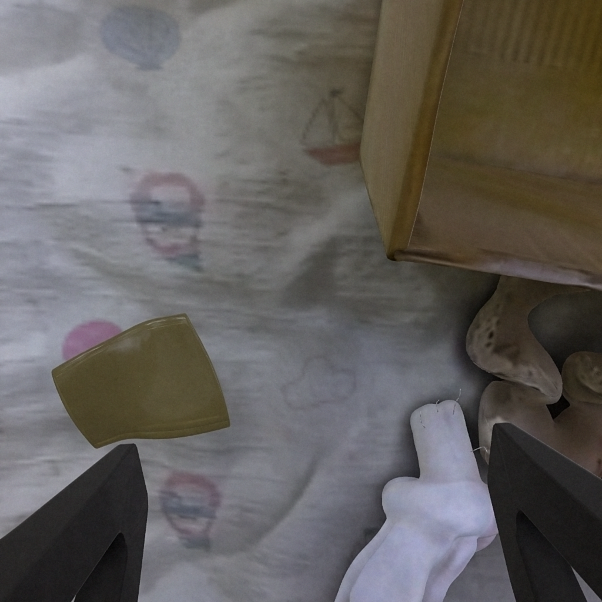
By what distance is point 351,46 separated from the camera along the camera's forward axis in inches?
8.11

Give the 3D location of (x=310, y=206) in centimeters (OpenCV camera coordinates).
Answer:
(0.3, -2.9, 20.0)

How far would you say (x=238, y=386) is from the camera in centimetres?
20.7

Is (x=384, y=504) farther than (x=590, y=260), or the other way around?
(x=384, y=504)

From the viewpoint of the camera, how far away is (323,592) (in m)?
0.206

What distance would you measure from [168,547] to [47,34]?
6.64 inches

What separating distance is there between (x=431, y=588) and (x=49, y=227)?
0.506ft

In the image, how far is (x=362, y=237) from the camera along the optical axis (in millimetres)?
200

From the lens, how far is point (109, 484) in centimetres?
9.5

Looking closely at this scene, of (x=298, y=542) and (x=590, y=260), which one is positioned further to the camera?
(x=298, y=542)

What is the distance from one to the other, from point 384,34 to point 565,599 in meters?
0.141

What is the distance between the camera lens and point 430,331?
206 mm

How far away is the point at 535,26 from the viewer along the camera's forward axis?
0.199 m

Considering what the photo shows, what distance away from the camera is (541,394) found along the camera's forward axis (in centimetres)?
19.5

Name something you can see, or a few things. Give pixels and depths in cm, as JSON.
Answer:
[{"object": "translucent olive flat sheet", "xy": [171, 390], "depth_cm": 19.8}]

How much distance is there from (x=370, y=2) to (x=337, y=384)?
4.69 inches

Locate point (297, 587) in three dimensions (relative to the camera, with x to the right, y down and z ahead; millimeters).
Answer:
(-1, 90, 206)
